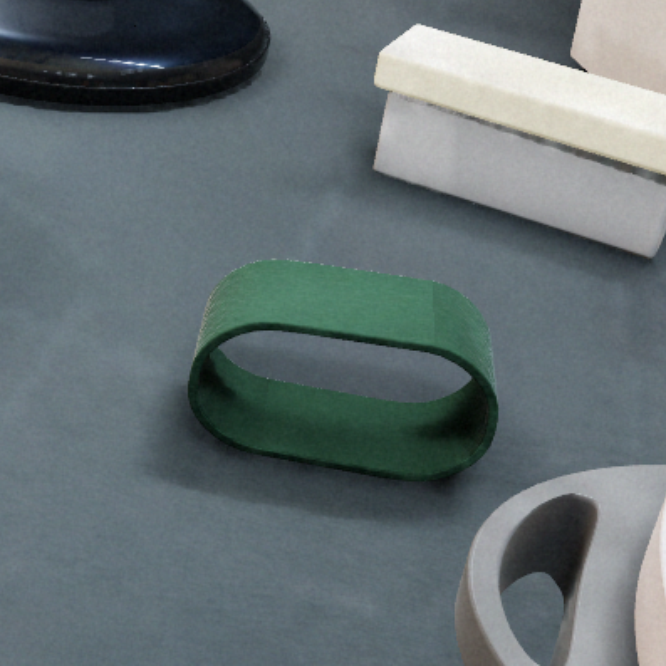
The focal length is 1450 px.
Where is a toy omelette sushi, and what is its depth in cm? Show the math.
Location: (530, 166)
Edge pixels: (504, 214), (552, 62)
Span in the image = √((552 - 504)² + (214 - 62)²) = 159 px
True span ≈ 3.8 cm
Depth = focal length · true span / span in the image = 1450 · 3.8 / 159 = 34.7 cm
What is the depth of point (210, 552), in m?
0.225
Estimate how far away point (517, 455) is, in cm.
25.8
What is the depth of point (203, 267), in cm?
30.2
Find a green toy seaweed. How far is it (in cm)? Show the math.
Location: (338, 291)
Edge pixels: (196, 344), (496, 394)
Span in the image = √((496 - 196)² + (394 - 344)²) = 304 px
True span ≈ 4.9 cm
Depth = focal length · true span / span in the image = 1450 · 4.9 / 304 = 23.4 cm
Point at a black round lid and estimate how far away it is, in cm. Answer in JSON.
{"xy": [49, 19], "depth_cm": 37.6}
